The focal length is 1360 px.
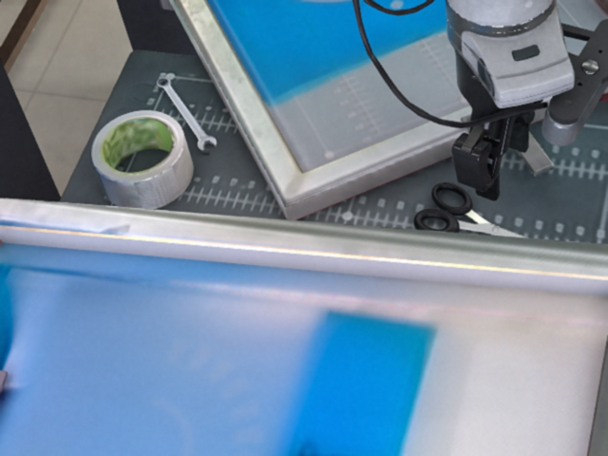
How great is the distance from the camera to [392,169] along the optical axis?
1.39 meters

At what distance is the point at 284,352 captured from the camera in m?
1.15

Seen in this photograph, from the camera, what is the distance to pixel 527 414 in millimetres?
1063

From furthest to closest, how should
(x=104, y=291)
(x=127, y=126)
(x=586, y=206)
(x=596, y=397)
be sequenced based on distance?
(x=127, y=126), (x=586, y=206), (x=104, y=291), (x=596, y=397)

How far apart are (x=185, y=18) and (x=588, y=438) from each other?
2.432 feet

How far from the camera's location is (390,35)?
1532 millimetres

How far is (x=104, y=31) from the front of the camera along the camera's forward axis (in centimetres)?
280.9

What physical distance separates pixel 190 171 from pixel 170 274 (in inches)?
8.85

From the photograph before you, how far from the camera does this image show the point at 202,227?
4.029ft

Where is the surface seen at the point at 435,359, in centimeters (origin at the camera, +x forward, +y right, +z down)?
(111.4, 10.8, 10.8)

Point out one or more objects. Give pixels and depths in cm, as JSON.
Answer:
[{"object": "tape roll", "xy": [114, 142], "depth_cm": 144.8}, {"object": "black handled scissors", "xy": [446, 216], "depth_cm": 135.8}, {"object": "silver wrench", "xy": [198, 129], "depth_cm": 148.1}]

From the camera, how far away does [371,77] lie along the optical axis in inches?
58.91

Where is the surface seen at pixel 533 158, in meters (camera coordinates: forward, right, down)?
(1.357, 0.229, -0.070)

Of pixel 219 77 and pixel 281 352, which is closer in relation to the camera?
pixel 281 352

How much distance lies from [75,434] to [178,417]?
91 millimetres

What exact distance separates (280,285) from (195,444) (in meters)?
0.17

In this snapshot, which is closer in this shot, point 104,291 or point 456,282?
point 456,282

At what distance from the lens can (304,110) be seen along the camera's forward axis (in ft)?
4.85
